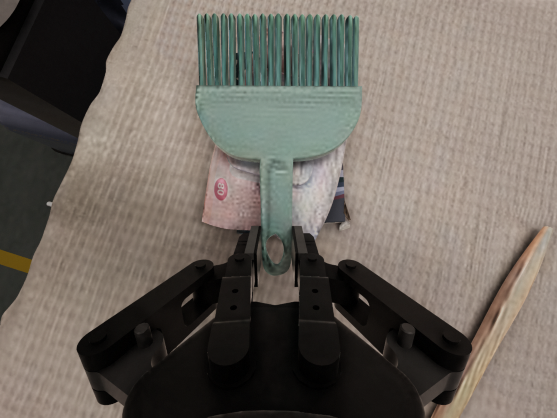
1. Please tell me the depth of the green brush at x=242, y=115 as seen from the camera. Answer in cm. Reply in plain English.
Looking through the camera, the green brush at x=242, y=115 is about 17.8 cm away.
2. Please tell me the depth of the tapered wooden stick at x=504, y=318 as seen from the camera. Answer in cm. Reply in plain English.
Looking through the camera, the tapered wooden stick at x=504, y=318 is about 20.6 cm away.
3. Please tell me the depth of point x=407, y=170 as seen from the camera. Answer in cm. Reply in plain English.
Looking through the camera, point x=407, y=170 is about 23.9 cm away.
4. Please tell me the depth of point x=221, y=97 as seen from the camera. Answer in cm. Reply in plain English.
Looking through the camera, point x=221, y=97 is about 17.9 cm away.
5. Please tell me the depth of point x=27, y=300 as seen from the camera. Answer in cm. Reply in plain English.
Looking through the camera, point x=27, y=300 is about 22.9 cm away.
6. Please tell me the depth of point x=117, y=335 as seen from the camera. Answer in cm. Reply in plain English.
Looking through the camera, point x=117, y=335 is about 8.8 cm away.
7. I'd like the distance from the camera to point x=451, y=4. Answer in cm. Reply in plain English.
Measured from the camera, point x=451, y=4 is 25.8 cm away.
